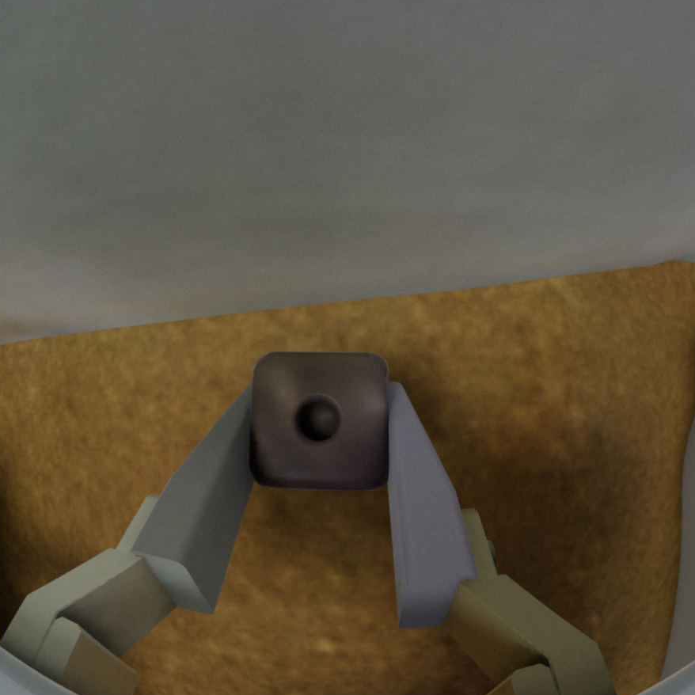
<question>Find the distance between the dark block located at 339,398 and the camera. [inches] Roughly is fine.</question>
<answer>about 4 in</answer>
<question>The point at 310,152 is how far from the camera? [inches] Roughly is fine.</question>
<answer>about 3 in</answer>
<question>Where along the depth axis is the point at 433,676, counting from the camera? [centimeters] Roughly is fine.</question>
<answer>about 14 cm</answer>
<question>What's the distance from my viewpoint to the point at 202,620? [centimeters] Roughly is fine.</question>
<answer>about 16 cm</answer>
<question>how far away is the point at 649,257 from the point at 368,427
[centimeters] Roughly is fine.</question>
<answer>about 22 cm</answer>
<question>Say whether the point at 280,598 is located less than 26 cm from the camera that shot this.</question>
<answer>yep</answer>
